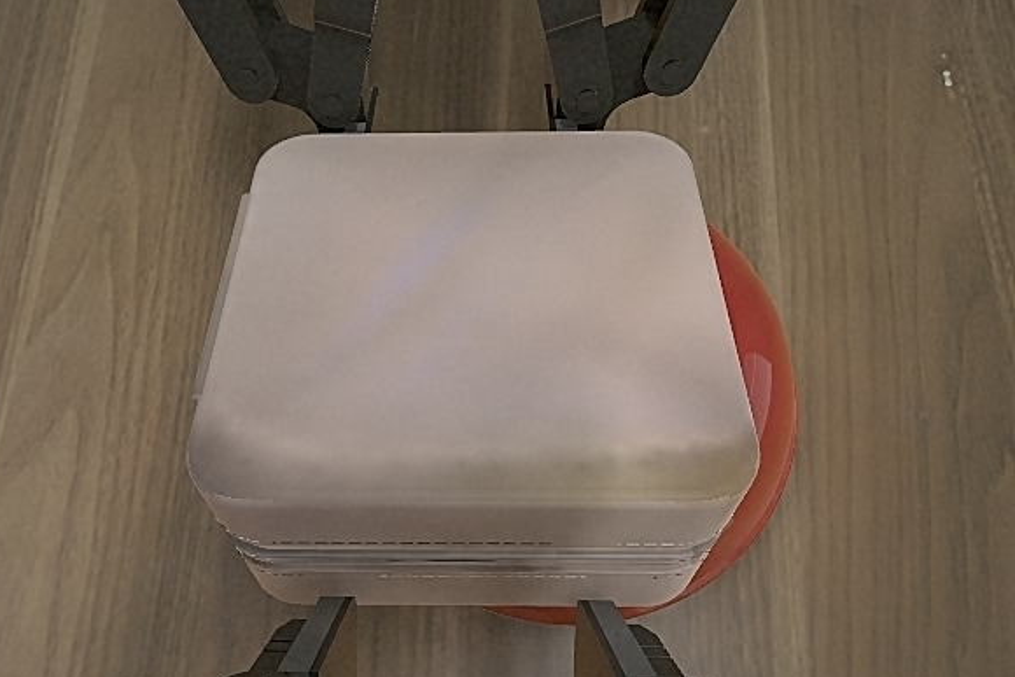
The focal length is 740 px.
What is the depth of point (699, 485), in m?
0.12
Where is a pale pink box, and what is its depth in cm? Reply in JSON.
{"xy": [522, 382], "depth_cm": 13.0}
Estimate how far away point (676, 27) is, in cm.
15.7
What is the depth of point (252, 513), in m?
0.12
